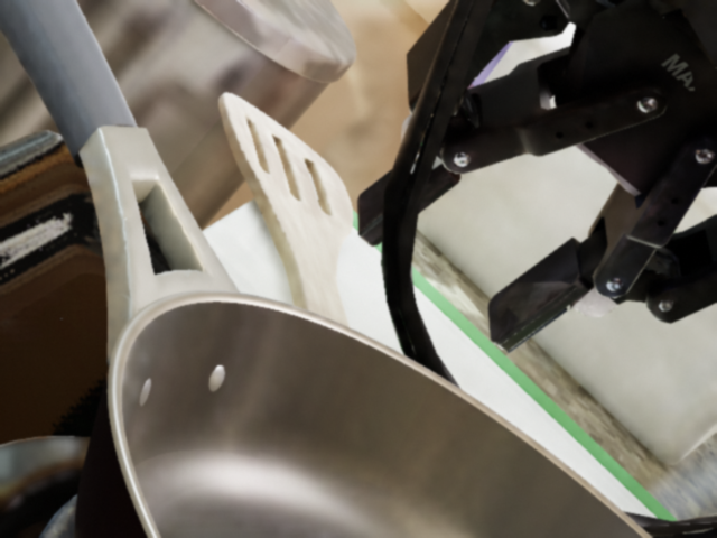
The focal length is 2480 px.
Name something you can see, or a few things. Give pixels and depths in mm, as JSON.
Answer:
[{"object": "wooden slotted spatula", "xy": [249, 131], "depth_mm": 901}]

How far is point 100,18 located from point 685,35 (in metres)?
1.203

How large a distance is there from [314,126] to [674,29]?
6.011 feet

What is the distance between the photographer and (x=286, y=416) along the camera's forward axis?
1.707ft

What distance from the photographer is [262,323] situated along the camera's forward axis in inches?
19.92

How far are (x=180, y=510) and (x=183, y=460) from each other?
11 millimetres

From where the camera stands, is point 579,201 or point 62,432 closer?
point 62,432

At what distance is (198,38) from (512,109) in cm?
114.8

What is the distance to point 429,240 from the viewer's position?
39.93 inches

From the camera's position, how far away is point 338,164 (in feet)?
8.313

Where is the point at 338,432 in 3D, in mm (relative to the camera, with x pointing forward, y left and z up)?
(531, 4, -35)

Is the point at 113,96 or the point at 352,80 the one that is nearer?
the point at 113,96

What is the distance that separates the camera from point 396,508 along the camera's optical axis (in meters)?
0.541

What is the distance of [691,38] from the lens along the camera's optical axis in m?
0.702

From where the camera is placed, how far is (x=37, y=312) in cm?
56.0

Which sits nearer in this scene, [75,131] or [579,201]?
[75,131]

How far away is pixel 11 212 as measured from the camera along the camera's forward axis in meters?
0.572

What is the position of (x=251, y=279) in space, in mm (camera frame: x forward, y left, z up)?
(810, 35, -3)
